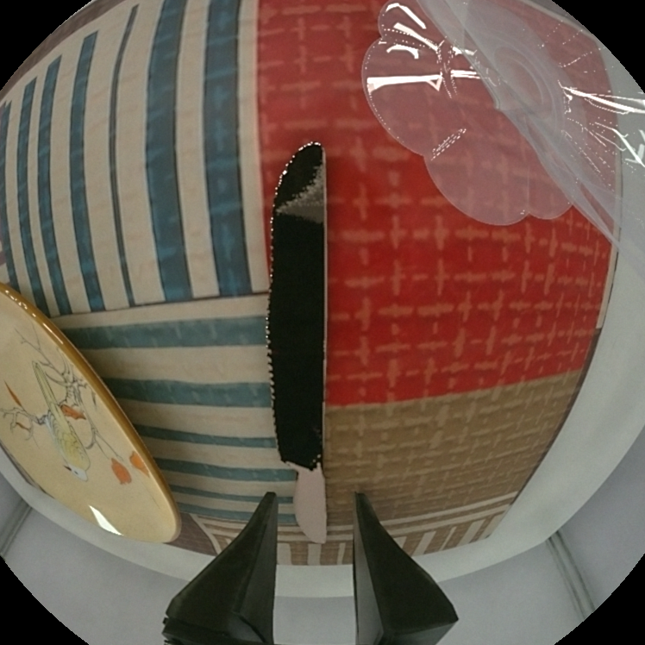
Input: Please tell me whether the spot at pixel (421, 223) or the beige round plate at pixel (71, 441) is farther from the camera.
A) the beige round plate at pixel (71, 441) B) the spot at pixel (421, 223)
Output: A
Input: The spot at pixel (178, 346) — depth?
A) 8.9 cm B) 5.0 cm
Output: A
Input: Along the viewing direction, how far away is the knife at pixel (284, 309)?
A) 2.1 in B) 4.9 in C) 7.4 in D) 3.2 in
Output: D
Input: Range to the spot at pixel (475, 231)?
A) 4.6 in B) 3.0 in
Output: B
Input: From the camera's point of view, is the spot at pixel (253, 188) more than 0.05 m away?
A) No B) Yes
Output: B
